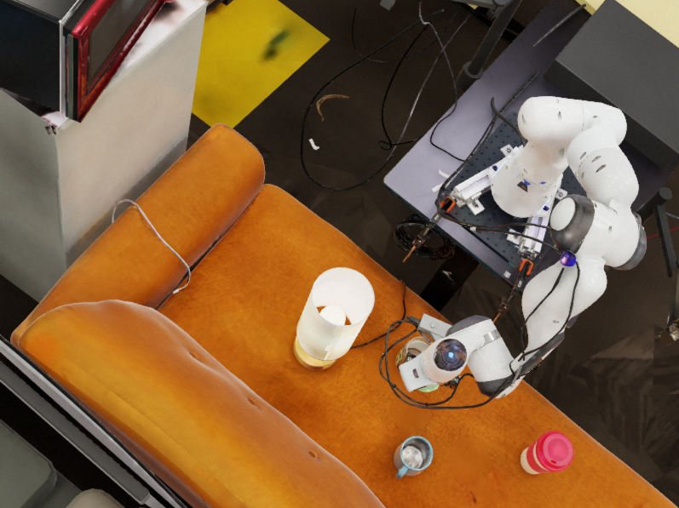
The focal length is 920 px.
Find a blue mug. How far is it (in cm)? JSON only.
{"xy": [417, 449], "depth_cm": 231.0}
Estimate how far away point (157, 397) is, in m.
1.794
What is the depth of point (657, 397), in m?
3.115
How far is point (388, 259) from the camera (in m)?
3.066
